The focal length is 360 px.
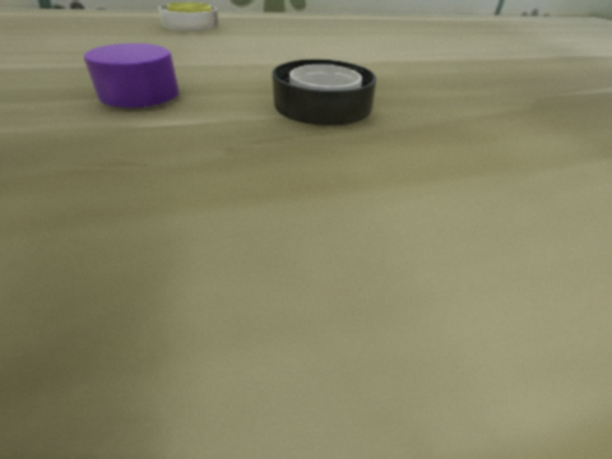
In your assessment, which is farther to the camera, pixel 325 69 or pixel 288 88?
pixel 325 69

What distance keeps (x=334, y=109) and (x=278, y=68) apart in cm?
3.6

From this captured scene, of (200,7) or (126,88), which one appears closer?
(126,88)

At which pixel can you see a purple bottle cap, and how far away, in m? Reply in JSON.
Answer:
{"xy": [151, 84], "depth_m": 0.146}

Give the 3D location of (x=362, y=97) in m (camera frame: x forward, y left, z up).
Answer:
(0.139, -0.022, 0.052)

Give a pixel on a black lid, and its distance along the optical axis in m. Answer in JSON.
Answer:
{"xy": [307, 106], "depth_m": 0.137}

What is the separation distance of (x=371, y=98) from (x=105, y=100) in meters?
0.106

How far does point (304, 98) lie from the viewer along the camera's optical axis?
0.136m

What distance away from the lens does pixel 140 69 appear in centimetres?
14.1

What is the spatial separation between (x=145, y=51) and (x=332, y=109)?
0.263 ft

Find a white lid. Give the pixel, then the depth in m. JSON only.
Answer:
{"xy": [213, 22], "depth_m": 0.264}

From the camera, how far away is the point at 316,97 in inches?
5.28

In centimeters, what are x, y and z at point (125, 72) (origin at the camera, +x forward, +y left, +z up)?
(13.9, 6.7, 5.9)

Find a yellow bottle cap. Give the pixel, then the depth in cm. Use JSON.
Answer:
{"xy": [181, 5], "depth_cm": 27.4}

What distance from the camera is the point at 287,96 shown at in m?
0.140

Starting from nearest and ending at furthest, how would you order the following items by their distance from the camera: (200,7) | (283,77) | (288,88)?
(288,88) → (283,77) → (200,7)

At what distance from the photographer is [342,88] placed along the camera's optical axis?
140 millimetres

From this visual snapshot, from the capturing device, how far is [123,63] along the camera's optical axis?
5.44 inches

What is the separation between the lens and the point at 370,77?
0.153 meters

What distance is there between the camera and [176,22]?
255 mm
